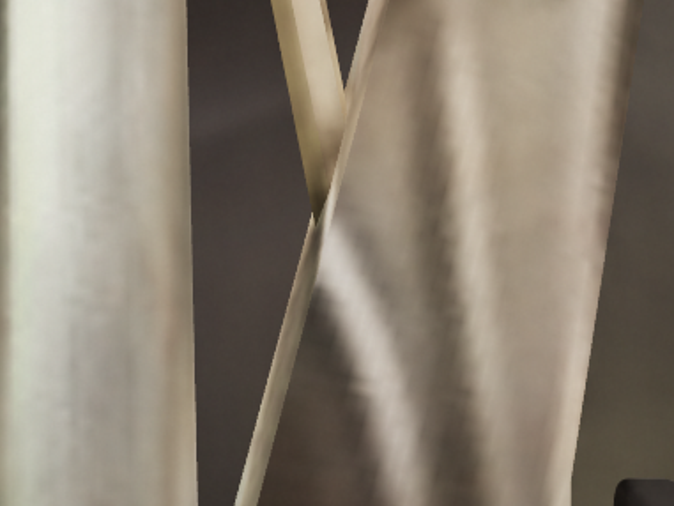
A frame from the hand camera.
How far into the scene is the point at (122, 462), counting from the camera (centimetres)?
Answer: Approximately 7.8 centimetres.
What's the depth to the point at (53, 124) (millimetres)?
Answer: Its depth is about 78 millimetres.
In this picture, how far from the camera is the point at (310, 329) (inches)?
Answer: The depth is 3.1 inches.
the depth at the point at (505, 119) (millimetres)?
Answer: Approximately 84 millimetres.
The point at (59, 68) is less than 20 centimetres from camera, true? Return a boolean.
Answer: True
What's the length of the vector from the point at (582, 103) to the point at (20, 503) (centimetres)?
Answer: Around 5.0 centimetres.
